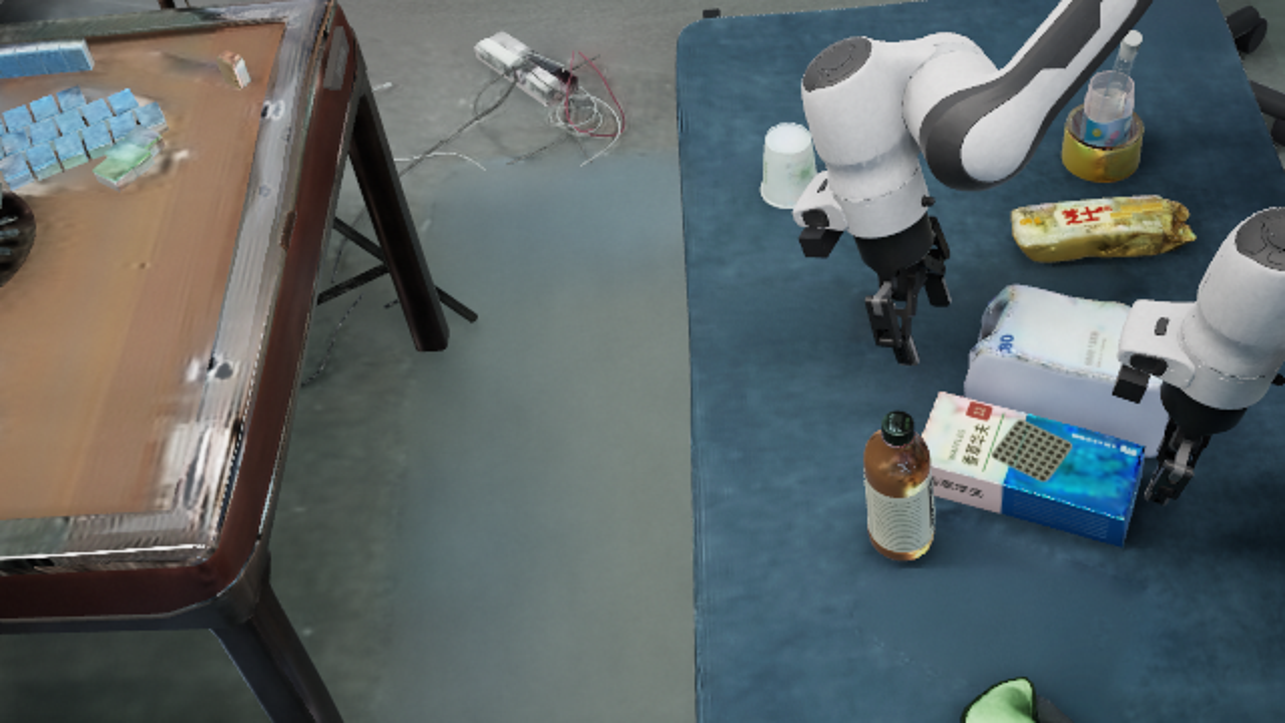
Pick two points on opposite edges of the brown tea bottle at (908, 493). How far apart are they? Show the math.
Real size ≈ 6.4 cm
Opposite edges: (865, 497), (933, 492)
Size in the image = sqrt((933 - 865)^2 + (497 - 492)^2) = 68 px
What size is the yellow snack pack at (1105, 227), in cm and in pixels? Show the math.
Real size ≈ 19.6 cm
Opposite edges: (1012, 234), (1184, 222)
Size in the image = sqrt((1184 - 1012)^2 + (234 - 222)^2) = 172 px
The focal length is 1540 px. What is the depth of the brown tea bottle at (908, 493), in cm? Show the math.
Distance = focal length * real size / size in the image = 1540 * 6.4 / 68 = 144.9 cm
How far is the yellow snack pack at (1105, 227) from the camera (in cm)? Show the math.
Distance = focal length * real size / size in the image = 1540 * 19.6 / 172 = 175.5 cm
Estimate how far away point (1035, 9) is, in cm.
207.6
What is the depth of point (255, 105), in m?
2.12
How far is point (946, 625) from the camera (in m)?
1.48
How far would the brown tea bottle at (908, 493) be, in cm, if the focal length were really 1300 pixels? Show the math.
Distance = focal length * real size / size in the image = 1300 * 6.4 / 68 = 122.4 cm
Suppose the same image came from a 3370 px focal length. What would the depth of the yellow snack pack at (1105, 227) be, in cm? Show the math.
Distance = focal length * real size / size in the image = 3370 * 19.6 / 172 = 384.0 cm
